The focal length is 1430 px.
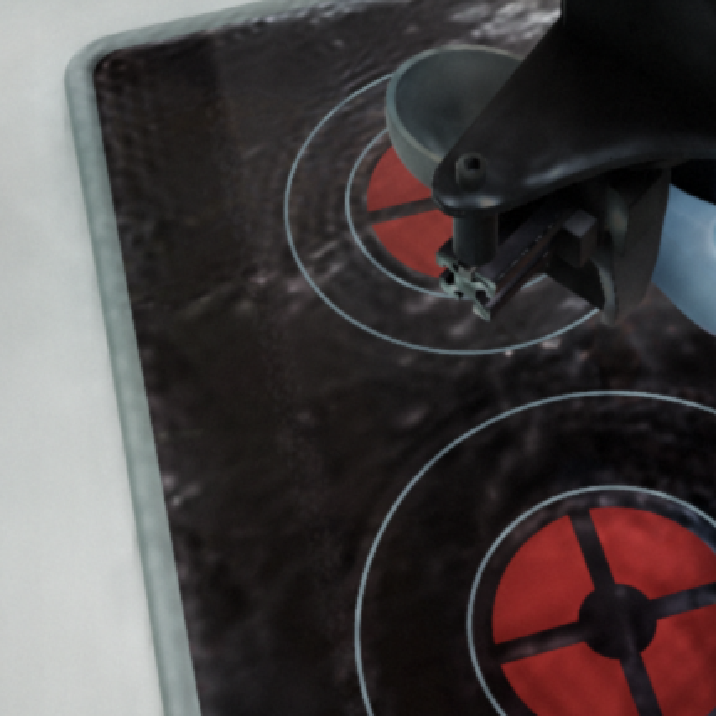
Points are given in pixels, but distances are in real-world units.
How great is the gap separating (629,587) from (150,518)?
103 mm

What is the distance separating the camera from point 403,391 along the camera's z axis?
322 mm

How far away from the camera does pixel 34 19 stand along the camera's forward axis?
1.311 ft

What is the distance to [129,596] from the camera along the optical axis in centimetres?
30.8

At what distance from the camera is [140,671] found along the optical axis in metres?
0.299

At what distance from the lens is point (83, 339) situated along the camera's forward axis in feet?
1.126

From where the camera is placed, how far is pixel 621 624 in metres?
0.289

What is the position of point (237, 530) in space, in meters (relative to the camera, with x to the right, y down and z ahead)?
(-0.026, 0.037, 0.309)

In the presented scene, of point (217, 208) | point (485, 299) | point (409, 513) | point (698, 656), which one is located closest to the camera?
point (485, 299)

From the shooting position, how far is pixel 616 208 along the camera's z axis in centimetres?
21.9

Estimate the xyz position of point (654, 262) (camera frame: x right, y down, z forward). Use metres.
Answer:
(0.053, -0.017, 0.250)

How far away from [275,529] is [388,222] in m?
0.083

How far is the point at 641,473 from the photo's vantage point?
305 millimetres

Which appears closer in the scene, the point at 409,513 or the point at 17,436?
the point at 409,513

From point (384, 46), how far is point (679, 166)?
0.135 metres

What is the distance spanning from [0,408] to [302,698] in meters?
0.102

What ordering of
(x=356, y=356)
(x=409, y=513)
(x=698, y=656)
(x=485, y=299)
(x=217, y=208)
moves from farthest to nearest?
(x=217, y=208), (x=356, y=356), (x=409, y=513), (x=698, y=656), (x=485, y=299)

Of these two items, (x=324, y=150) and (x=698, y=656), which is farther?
(x=324, y=150)

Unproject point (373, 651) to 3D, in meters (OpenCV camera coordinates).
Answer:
(0.003, 0.059, 0.292)

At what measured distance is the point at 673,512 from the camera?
0.300m

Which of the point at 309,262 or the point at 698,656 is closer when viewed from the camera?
the point at 698,656

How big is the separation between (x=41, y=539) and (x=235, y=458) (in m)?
0.045
